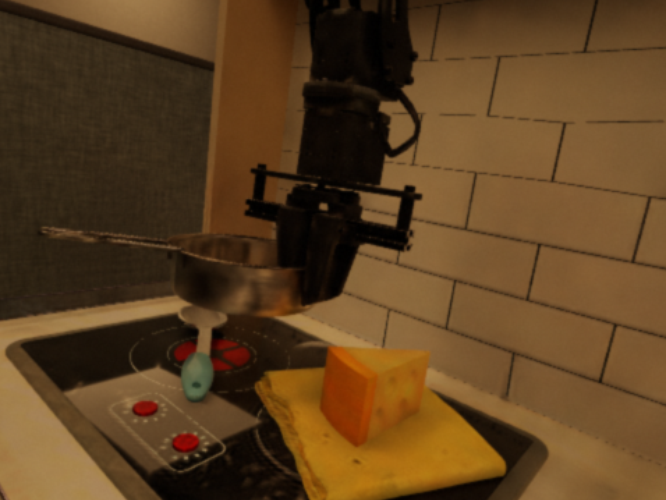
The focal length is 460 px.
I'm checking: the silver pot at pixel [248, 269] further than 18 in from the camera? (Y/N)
N
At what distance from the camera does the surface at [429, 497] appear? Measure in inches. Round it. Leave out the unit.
8
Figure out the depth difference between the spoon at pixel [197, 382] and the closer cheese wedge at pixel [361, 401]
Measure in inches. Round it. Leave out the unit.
2
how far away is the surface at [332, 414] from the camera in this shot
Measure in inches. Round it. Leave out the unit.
9
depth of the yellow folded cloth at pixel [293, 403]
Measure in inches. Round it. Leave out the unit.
9
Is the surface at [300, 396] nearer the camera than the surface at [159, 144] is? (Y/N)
Y
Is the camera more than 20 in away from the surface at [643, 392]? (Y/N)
N
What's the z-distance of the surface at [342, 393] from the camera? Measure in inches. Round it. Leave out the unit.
9
